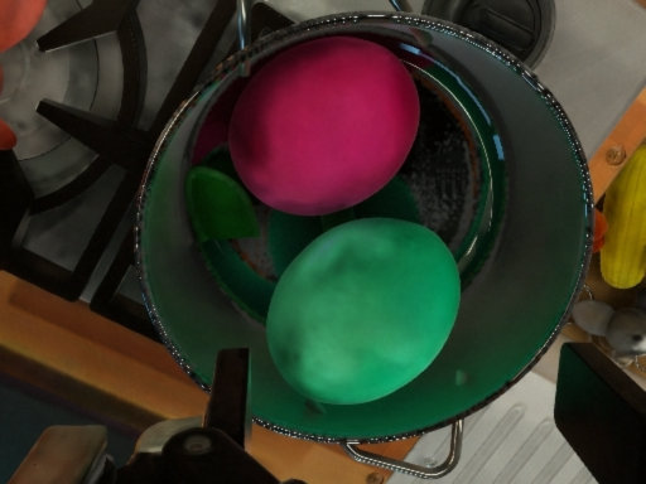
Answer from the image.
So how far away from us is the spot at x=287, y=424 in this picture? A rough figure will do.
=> That's 0.22 meters.
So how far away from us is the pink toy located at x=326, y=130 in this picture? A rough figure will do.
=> That's 0.20 meters.
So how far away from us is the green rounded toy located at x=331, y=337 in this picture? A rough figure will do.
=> That's 0.20 meters.
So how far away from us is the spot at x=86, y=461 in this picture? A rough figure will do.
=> That's 0.10 meters.
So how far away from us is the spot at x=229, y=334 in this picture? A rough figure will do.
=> That's 0.24 meters.
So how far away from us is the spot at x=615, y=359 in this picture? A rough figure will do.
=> That's 0.43 meters.
